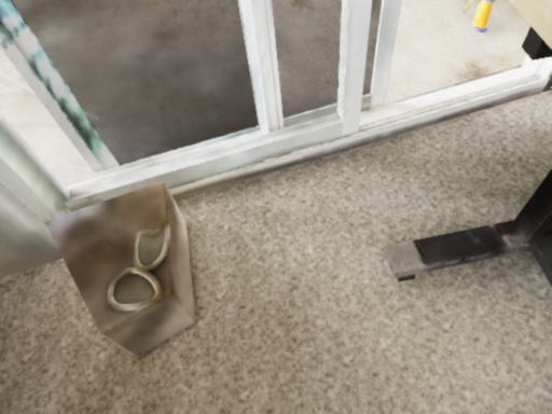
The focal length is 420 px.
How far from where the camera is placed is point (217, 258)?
3.690 feet

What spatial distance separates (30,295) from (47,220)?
0.823 ft

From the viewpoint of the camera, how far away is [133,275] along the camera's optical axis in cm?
89.4

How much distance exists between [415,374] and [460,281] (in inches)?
10.18

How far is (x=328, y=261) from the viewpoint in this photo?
1.09 m

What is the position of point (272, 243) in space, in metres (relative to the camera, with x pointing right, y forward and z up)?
(-0.010, 1.134, -0.098)

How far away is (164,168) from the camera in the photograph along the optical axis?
1.17m

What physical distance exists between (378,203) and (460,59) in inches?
31.72

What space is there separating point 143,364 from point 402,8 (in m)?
1.71

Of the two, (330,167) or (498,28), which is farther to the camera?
(498,28)

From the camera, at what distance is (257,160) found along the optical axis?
1.23 m

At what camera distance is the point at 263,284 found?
1.07 m

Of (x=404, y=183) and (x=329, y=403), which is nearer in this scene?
(x=329, y=403)

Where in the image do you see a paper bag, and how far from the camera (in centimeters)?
[150, 284], 88.0 centimeters

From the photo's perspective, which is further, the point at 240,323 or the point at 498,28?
the point at 498,28

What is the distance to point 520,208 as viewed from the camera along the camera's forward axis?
1121 mm

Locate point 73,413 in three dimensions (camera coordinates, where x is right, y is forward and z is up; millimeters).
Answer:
(-457, 945, -467)

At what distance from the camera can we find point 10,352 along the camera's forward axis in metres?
1.04
